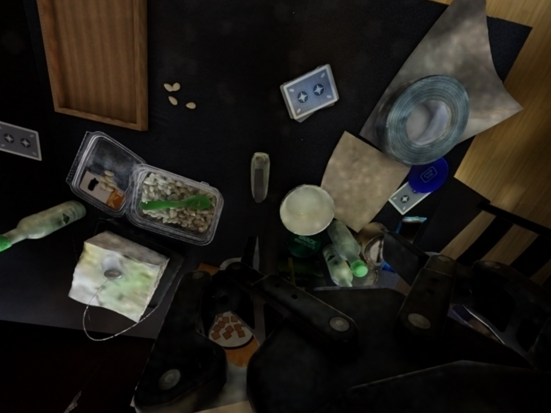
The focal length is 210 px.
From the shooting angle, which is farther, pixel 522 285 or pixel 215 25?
pixel 215 25

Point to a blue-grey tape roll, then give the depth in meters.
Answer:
[447, 91], 0.375 meters

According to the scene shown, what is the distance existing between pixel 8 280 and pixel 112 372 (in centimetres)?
72.2

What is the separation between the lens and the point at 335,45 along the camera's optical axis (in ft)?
1.271

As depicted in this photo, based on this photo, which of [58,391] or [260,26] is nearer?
[260,26]

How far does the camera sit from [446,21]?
371 mm

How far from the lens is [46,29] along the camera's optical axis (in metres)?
0.358

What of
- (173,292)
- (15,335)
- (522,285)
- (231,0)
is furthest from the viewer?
(15,335)

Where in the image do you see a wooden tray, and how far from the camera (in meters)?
(140, 57), 0.376 meters

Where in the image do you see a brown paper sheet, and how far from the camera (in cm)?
(348, 177), 47.6 cm

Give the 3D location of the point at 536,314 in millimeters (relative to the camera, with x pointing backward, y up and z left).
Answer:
(-77, -40, -96)

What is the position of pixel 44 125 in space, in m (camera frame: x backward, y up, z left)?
(-0.437, 0.168, 0.478)

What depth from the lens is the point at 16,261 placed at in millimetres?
565

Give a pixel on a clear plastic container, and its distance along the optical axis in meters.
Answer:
[159, 227], 0.463 meters

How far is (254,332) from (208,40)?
0.474m

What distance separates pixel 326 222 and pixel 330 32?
1.165ft

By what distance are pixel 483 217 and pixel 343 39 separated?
158.0 centimetres

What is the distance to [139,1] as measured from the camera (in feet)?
1.137

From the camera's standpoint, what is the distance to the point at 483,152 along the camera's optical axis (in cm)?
118.6

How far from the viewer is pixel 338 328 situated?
0.064 metres

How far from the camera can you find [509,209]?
1316mm

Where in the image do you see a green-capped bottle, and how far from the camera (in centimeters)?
[68,213], 46.4 centimeters
